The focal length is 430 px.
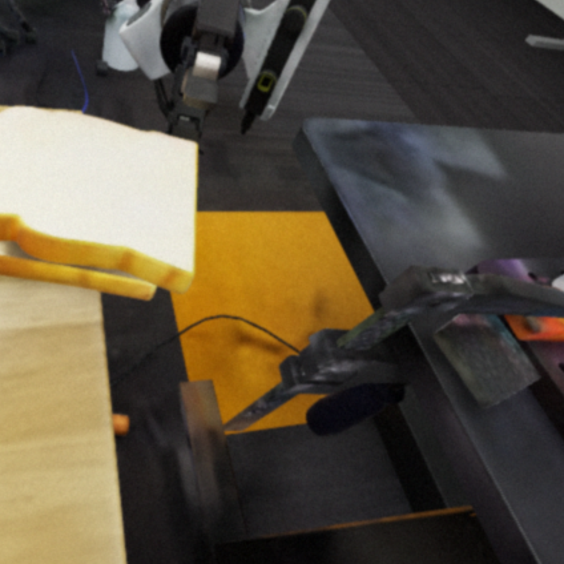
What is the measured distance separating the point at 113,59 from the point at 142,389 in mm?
1217

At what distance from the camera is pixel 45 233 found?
178 millimetres

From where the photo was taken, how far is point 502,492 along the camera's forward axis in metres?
0.23

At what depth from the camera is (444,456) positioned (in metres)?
1.05

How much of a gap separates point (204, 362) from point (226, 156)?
743 millimetres

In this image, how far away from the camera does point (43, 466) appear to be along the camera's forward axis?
16.6 centimetres

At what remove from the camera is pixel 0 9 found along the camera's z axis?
132.8 centimetres

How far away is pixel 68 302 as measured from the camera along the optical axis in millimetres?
204

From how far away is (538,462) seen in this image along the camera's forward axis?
0.814 ft

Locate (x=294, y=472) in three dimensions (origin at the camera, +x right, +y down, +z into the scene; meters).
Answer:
(-0.020, 0.380, 0.978)

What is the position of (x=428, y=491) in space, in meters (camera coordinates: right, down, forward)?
(0.229, 0.393, 1.020)

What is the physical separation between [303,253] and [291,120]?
2.154ft

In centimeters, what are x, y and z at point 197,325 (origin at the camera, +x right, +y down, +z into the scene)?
(-24.1, 9.8, 103.9)

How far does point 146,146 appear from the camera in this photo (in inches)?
9.61

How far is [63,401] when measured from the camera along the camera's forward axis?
181 millimetres
